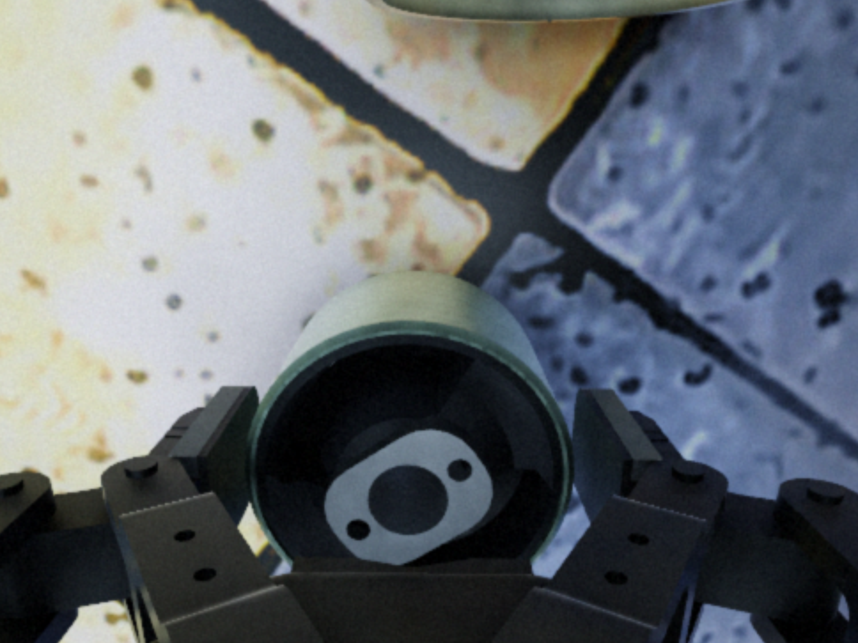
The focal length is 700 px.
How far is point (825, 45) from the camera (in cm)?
14.9
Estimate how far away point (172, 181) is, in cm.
16.1
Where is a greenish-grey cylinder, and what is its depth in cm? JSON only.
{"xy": [447, 404], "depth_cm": 12.6}
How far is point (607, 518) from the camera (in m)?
0.088
